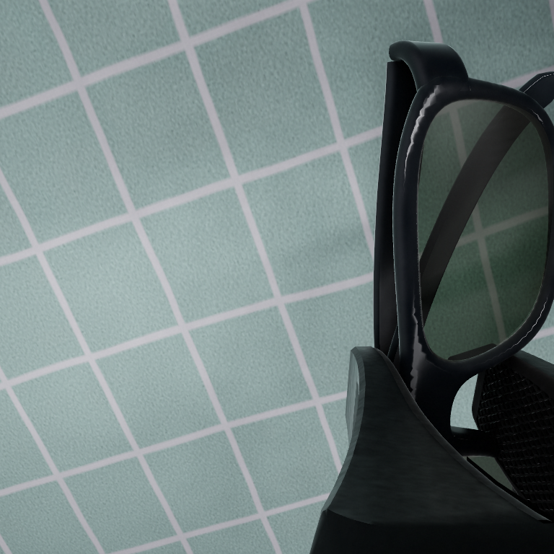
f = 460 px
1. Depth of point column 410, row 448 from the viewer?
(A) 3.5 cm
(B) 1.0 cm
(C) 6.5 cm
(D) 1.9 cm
C
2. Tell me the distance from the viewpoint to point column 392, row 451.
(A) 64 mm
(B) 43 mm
A
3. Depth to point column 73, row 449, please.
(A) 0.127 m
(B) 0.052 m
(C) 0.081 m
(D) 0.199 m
D
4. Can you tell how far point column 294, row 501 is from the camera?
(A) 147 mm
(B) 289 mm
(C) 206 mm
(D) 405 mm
C
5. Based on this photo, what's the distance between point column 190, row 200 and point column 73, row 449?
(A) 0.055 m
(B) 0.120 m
B
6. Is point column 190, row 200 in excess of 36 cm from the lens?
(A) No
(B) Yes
A
